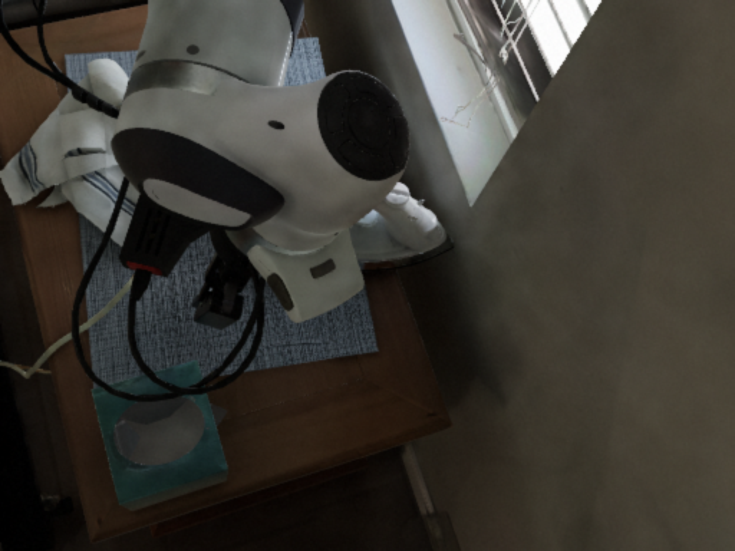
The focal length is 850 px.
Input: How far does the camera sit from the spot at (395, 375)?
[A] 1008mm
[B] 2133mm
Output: [A]
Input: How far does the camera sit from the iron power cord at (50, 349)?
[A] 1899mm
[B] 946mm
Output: [B]
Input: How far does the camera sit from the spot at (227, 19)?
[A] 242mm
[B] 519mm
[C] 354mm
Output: [B]
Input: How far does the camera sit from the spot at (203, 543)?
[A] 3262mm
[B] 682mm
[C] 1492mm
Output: [C]
